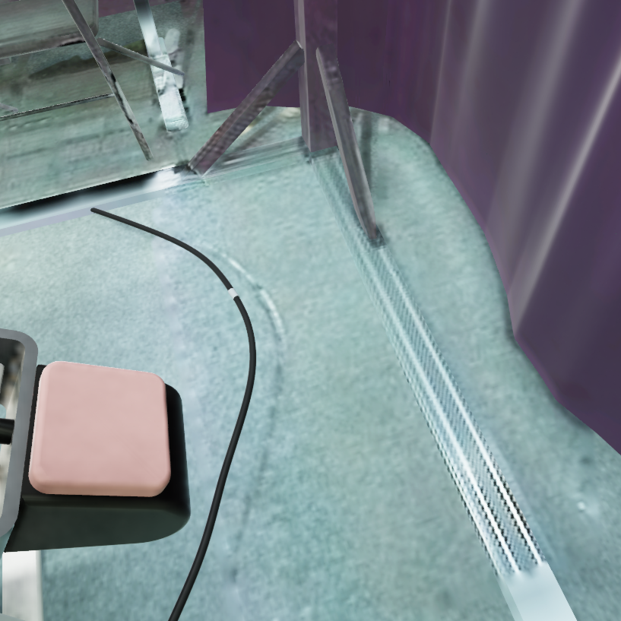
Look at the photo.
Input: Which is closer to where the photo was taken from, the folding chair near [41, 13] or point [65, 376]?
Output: point [65, 376]
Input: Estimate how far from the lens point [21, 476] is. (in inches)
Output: 3.2
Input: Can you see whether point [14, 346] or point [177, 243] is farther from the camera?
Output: point [177, 243]
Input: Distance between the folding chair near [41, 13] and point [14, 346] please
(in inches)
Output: 59.7
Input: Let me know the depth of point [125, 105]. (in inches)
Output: 55.9
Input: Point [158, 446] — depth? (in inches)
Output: 3.6
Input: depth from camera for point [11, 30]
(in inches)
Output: 49.8
